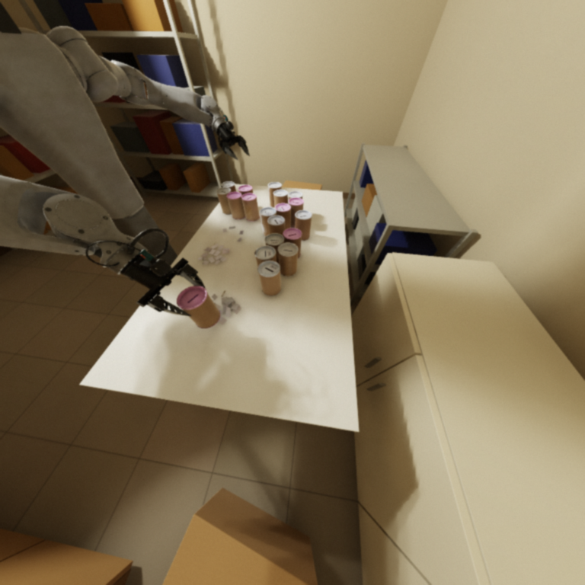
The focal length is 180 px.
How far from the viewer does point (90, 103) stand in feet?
1.753

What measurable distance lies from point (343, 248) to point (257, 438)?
3.638ft

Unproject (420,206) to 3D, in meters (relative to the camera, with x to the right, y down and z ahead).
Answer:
(0.756, -0.509, 1.040)

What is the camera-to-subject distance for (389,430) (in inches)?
24.72

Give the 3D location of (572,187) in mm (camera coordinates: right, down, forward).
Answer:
(929, -348, 586)

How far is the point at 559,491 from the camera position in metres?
0.367

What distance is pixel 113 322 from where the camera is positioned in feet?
4.565

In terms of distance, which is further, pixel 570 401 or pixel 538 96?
pixel 538 96

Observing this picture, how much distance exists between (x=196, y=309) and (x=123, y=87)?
3.134ft

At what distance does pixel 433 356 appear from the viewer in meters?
0.530

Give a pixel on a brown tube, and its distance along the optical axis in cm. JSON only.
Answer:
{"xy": [201, 318], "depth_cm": 46.2}

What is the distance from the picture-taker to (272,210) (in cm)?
78.3

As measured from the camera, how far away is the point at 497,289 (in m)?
0.686

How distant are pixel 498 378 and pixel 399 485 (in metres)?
0.431

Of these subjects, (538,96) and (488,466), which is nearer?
(488,466)

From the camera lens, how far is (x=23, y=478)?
881 millimetres

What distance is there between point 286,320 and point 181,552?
0.816 metres

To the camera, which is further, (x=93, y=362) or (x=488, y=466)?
(x=93, y=362)
